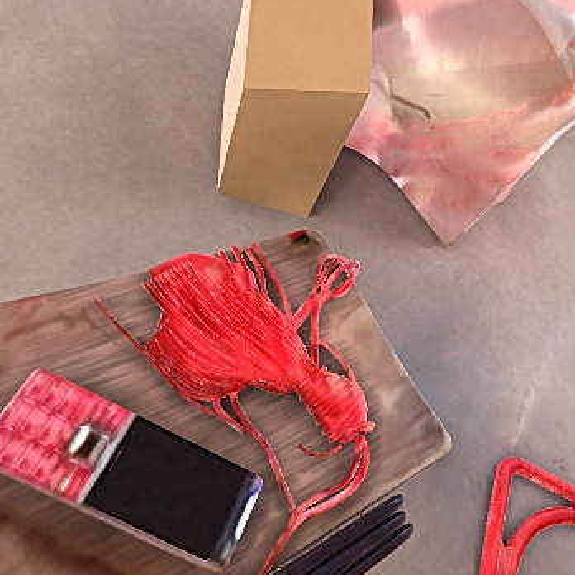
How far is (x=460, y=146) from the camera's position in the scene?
75.7cm

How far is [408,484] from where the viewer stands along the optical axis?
593 millimetres

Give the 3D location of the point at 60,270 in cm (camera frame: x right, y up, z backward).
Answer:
(-27.2, 1.3, -61.7)

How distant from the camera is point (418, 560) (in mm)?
544

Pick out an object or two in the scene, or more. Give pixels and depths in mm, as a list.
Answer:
- pink crumpled container (463, 12): 683 mm
- mobile phone (159, 486): 217 mm
- red string tassels (212, 304): 283 mm

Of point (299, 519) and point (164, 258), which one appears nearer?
point (299, 519)

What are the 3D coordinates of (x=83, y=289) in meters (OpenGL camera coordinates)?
(-0.112, -0.005, -0.281)

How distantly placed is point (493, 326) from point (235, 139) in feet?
1.57

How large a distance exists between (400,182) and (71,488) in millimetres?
769

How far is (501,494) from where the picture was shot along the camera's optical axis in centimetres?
60.7

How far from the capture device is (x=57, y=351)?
258mm

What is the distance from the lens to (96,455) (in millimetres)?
216

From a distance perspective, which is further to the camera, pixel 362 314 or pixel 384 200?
pixel 384 200

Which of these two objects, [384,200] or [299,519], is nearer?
[299,519]

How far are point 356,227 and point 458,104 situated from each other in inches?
8.56

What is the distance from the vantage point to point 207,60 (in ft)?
2.93

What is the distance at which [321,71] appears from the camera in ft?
2.01

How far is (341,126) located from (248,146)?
4.81 inches
